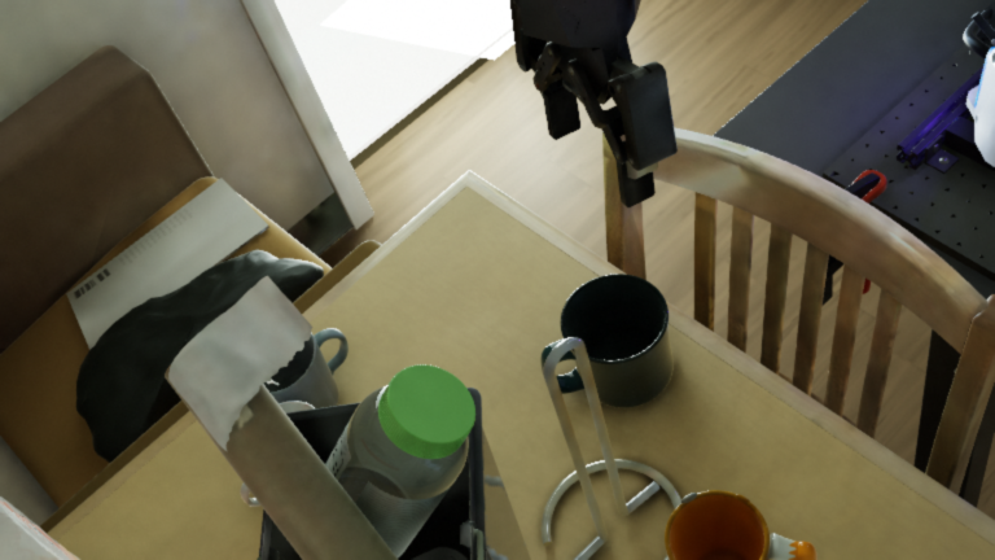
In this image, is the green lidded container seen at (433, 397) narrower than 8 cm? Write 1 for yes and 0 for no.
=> 1
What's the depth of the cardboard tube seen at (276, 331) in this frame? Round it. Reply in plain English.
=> Depth: 77 cm.
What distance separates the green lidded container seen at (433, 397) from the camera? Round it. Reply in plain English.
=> Roughly 74 cm.
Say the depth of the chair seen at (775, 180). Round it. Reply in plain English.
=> The chair seen at (775, 180) sits about 117 cm away.
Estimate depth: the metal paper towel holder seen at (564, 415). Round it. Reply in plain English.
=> 90 cm from the camera.
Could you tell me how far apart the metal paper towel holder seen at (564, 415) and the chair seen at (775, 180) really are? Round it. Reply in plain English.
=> Straight line: 41 cm.
